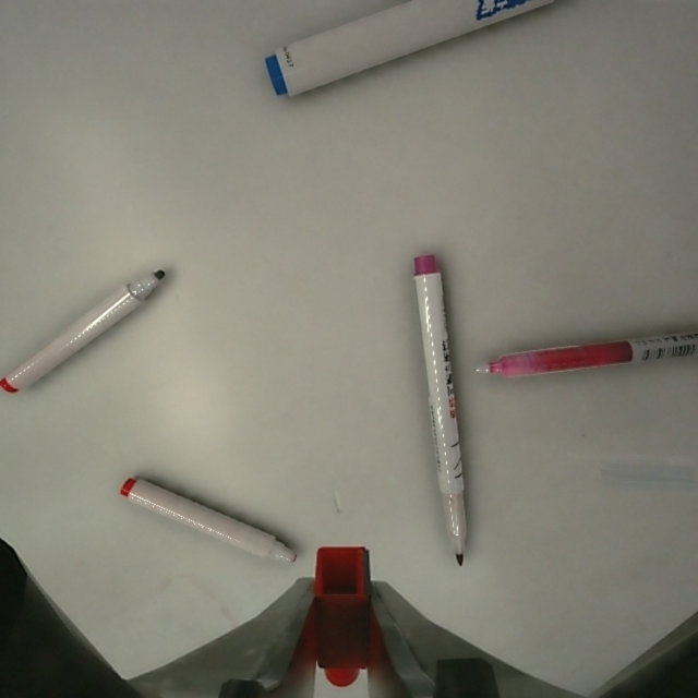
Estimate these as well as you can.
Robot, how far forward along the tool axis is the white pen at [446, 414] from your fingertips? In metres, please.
Approx. 0.081m.
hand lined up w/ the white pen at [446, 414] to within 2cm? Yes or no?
No
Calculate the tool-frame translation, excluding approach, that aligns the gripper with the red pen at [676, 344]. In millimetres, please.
It's 135mm to the right and 28mm up in the gripper's frame.
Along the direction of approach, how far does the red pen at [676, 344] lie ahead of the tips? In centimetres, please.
8.7cm or so.
